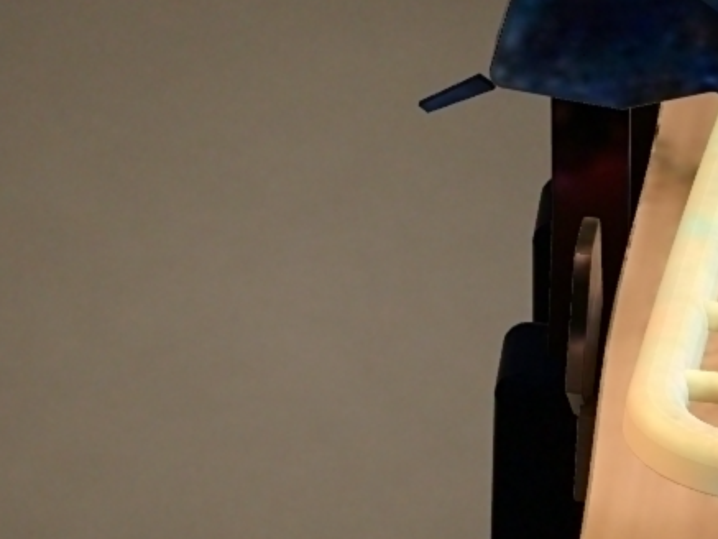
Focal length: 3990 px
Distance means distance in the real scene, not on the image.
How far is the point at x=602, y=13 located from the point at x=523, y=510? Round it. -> About 11 cm.
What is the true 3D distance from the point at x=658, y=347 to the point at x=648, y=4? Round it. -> About 15 cm.
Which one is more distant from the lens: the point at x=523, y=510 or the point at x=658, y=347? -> The point at x=523, y=510.
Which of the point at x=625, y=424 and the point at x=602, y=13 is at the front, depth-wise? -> The point at x=625, y=424.
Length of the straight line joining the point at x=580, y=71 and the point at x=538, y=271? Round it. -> About 10 cm.
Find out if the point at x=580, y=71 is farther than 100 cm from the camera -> No.
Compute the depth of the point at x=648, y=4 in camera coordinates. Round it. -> About 71 cm.
